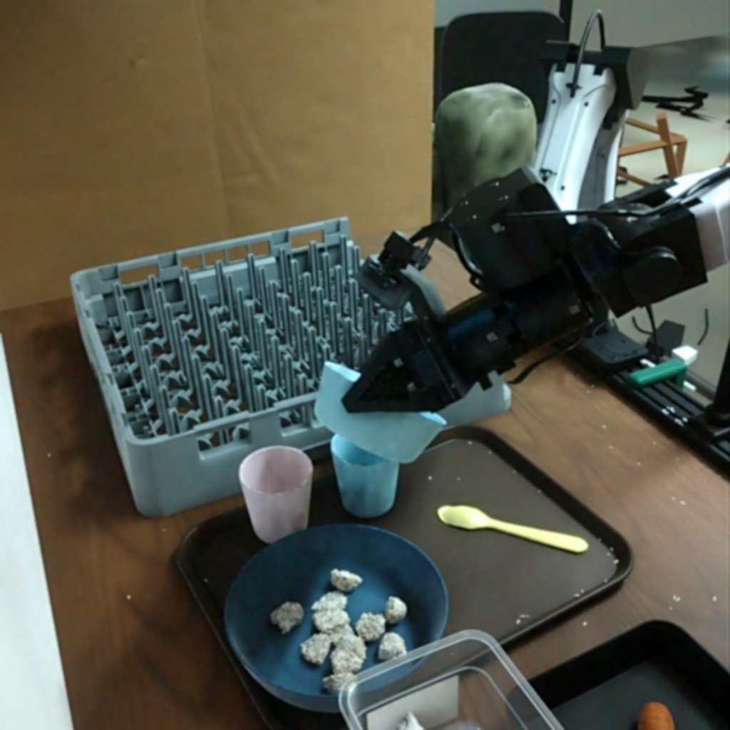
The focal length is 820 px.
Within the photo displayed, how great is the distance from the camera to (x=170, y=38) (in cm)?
127.2

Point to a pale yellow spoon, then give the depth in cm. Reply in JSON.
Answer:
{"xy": [470, 518], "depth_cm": 89.3}

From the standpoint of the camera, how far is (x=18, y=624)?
1.739ft

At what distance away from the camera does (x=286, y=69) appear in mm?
1367

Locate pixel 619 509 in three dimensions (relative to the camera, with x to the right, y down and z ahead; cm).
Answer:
(28.4, 16.1, 91.8)

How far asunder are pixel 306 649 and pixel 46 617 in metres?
0.238

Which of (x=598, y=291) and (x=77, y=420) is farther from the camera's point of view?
(x=77, y=420)

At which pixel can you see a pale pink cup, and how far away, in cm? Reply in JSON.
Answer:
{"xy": [268, 503], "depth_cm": 83.3}

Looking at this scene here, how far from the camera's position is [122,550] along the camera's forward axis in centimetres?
88.8

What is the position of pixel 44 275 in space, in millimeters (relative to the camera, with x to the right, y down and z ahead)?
(-535, -149, 1377)

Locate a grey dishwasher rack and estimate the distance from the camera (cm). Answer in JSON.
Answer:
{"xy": [210, 476], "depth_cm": 93.4}

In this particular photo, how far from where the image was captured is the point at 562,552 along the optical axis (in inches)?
33.86

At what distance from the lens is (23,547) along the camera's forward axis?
707 mm

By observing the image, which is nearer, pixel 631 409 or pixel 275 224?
pixel 631 409

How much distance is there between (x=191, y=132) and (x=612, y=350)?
75.8cm

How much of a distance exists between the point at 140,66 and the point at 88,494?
68.7cm

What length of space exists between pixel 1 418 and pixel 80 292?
38.0cm

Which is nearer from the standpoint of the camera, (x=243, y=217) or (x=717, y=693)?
(x=717, y=693)

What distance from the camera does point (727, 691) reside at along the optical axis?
682 millimetres

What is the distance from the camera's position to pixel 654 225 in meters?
0.568
